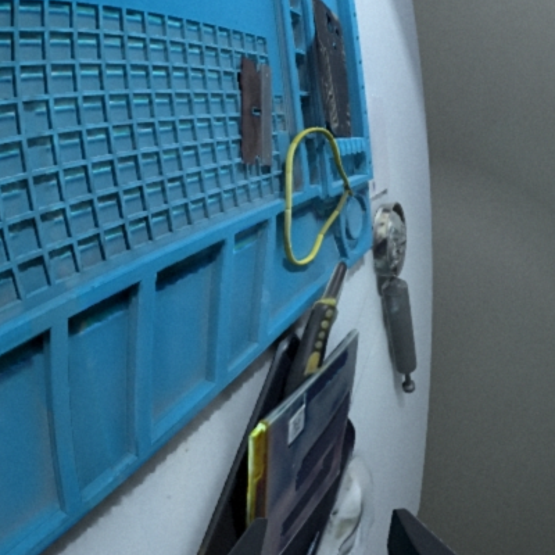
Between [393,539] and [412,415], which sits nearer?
[393,539]

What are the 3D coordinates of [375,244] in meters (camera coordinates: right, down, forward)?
(0.064, -0.021, 0.259)

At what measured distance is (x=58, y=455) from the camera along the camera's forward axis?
75 millimetres

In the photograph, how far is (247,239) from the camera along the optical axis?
13.8 cm

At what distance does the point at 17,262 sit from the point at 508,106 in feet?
1.743

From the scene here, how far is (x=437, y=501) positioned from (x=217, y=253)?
2.527ft

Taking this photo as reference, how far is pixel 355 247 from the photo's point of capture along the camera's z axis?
22.8 cm

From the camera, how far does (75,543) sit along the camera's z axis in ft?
0.267

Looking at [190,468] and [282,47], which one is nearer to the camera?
[190,468]

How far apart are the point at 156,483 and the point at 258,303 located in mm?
70

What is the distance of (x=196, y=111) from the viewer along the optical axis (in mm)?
113

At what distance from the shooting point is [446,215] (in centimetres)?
50.7

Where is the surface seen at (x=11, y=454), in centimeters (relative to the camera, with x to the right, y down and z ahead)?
(-5.7, 3.8, 6.8)

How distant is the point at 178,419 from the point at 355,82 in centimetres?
19.1

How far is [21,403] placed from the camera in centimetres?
7.1

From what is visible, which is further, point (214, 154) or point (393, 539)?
point (214, 154)

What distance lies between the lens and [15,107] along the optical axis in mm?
65
